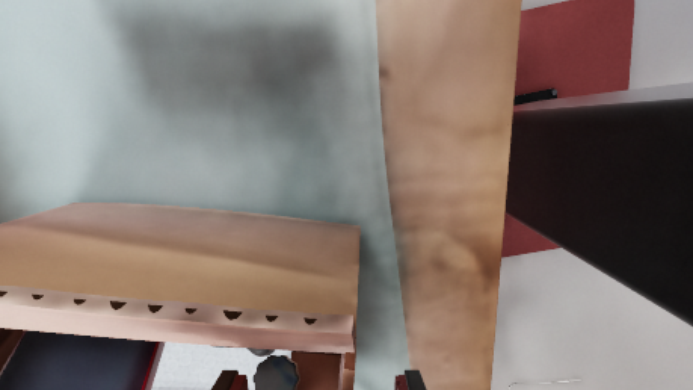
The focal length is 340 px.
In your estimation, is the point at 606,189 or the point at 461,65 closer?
the point at 461,65

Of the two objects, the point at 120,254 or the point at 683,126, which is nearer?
the point at 120,254

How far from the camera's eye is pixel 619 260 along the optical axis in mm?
289

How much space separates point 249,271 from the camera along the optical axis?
15.9 cm

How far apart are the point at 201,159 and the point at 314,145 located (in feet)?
0.255

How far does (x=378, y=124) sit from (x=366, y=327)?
0.151m

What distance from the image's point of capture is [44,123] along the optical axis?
0.239 m

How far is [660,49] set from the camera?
70.7 cm

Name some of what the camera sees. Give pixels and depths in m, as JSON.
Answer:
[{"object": "black tripod clamp", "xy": [280, 371], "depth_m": 0.205}]

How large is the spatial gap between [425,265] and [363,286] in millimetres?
49

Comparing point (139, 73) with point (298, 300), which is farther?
point (139, 73)

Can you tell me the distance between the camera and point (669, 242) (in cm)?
23.9

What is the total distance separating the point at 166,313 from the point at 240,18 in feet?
0.678

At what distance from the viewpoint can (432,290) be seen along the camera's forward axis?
0.255 meters

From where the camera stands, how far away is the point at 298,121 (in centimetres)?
23.4

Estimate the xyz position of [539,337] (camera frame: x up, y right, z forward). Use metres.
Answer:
(-0.375, 0.497, 0.824)

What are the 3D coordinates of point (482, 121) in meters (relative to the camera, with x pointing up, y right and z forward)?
(0.043, 0.089, 0.232)

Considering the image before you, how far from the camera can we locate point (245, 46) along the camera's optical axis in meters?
0.227
